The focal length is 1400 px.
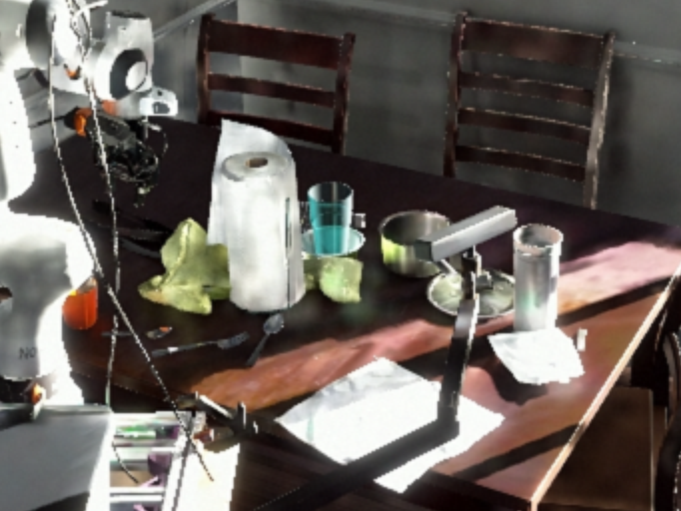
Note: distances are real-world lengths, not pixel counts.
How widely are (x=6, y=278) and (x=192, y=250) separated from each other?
741 millimetres

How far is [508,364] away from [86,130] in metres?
0.85

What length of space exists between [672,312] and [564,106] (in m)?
0.94

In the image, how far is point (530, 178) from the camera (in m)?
3.76

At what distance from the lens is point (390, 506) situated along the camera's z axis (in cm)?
334.9

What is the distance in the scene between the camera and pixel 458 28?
3.56 metres

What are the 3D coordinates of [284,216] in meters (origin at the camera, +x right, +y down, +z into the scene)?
(-0.103, -0.072, 2.600)

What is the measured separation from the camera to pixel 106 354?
257.3 cm

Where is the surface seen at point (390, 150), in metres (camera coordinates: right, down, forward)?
(0.141, -0.294, 3.947)

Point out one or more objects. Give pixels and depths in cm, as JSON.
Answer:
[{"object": "paper towel roll", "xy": [240, 198], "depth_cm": 256.4}, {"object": "yellow-green cloth", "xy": [180, 280], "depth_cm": 267.1}]

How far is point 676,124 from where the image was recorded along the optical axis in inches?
137.20

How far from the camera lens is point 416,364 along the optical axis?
2.52 meters

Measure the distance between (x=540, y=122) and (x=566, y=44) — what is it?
0.21 meters

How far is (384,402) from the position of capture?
95.06 inches

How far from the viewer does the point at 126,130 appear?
241.2cm
